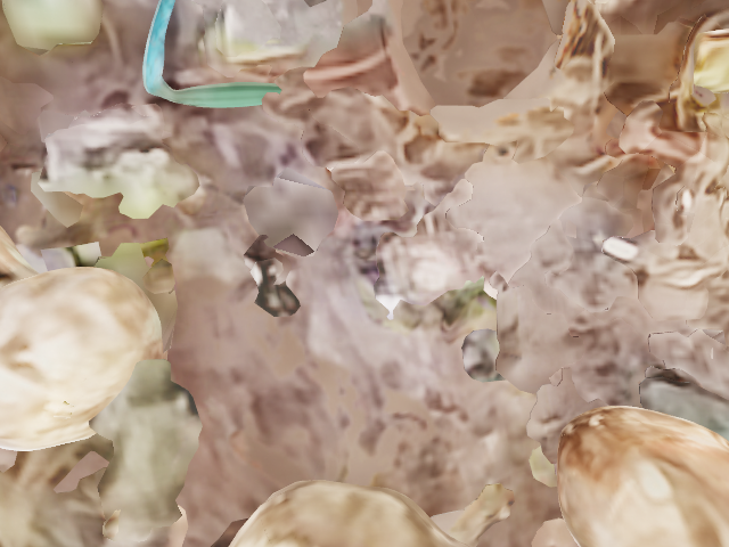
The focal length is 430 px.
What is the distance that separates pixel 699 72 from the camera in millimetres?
133

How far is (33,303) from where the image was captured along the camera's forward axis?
10.0 centimetres

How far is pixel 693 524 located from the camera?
0.304 ft

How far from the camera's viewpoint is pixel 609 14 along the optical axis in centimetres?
14.8

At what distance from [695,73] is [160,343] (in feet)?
0.601

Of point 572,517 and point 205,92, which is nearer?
point 572,517

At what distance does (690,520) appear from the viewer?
0.093m

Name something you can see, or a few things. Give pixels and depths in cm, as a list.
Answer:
- blue green strip (155,45): 14.6 cm

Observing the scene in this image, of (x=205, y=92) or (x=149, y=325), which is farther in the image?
(x=205, y=92)

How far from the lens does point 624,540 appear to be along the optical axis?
9.8cm

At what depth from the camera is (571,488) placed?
113mm

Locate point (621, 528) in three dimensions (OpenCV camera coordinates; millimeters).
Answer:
(60, 59, 99)

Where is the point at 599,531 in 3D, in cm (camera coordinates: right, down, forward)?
(5.7, 6.3, 10.4)

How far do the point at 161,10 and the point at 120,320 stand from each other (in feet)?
0.363

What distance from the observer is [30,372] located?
97 millimetres

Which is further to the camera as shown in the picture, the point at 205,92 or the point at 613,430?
the point at 205,92
